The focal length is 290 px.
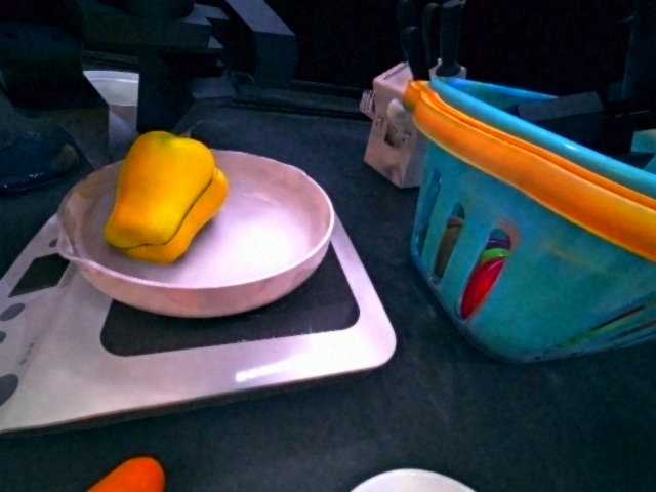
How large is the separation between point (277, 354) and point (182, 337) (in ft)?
0.132

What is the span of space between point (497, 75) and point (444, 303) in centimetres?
47.5

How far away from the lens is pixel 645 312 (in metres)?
0.128

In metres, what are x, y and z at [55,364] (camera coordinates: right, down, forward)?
(-0.099, 0.043, 0.107)

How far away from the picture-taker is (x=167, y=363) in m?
0.114

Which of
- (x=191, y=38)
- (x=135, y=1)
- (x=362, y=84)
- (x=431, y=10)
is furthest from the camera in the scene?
(x=362, y=84)

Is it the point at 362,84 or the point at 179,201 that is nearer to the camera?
the point at 179,201

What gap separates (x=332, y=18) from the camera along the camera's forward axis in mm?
595

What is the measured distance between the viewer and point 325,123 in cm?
50.2

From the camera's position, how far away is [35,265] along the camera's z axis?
5.79 inches

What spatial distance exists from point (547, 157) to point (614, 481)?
16.4cm

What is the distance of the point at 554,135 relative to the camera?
0.343ft

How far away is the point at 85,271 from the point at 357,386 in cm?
13.1

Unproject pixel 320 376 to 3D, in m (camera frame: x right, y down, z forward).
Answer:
(-0.003, 0.054, 0.122)

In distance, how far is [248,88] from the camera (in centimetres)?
59.8

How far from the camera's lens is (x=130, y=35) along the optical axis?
10.9cm

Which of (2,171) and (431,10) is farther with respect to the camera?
(431,10)
